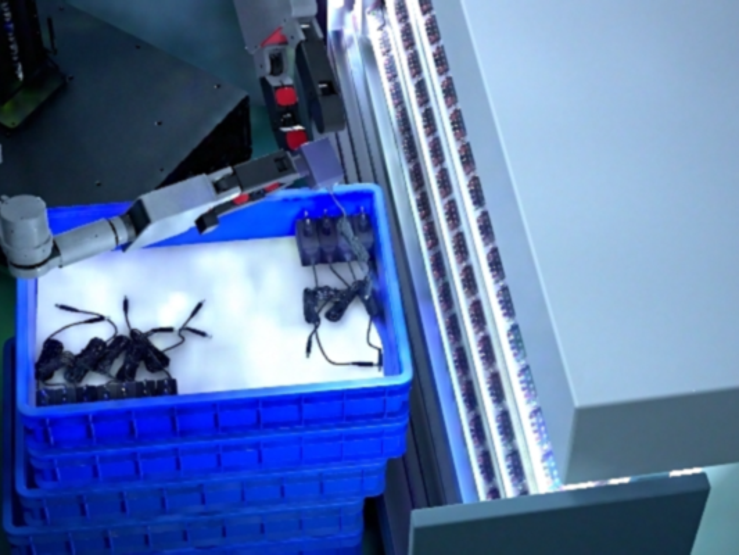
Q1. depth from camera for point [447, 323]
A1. 3.26 m

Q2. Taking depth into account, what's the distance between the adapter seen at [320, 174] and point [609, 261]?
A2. 1.18 m

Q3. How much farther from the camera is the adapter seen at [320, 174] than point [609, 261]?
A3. 1.14 m

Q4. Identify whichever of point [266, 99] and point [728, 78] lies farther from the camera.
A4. Point [266, 99]

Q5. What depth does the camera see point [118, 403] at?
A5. 2.86 m

